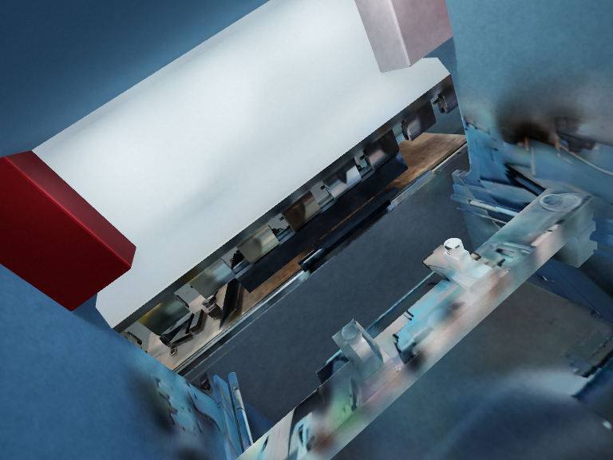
I want to know how far the spot at pixel x=158, y=136 is from the camera. I need it in cm. Roughly 90.0cm from the viewpoint.
Is the spot at pixel x=179, y=265 in front of the spot at pixel x=165, y=339, as seen from the camera? yes
how far is it the spot at pixel x=320, y=228 to the spot at pixel x=165, y=339
I need it in cm. Best guess: 90.4cm.
Answer this for the image: the spot at pixel x=228, y=164 closer to the camera than the spot at pixel x=320, y=228? yes
